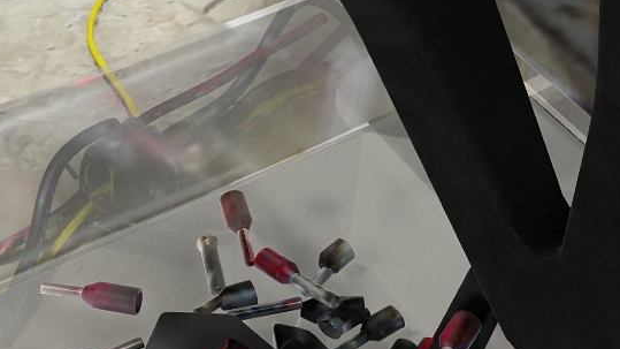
Which has the larger depth value, point (575, 213) or point (536, 13)?
A. point (575, 213)
B. point (536, 13)
Answer:
B. point (536, 13)
Is the distance from the camera to point (282, 338) greater than the distance to point (426, 80)?
A. Yes
B. No
Answer:
A. Yes
What distance is point (398, 326) from the camera at?
A. 31.5 cm
B. 16.7 cm
Answer:
B. 16.7 cm
I'm wondering how far point (398, 326) is from point (426, 80).
A. 9.0 cm
B. 3.4 cm
C. 5.6 cm
Answer:
A. 9.0 cm
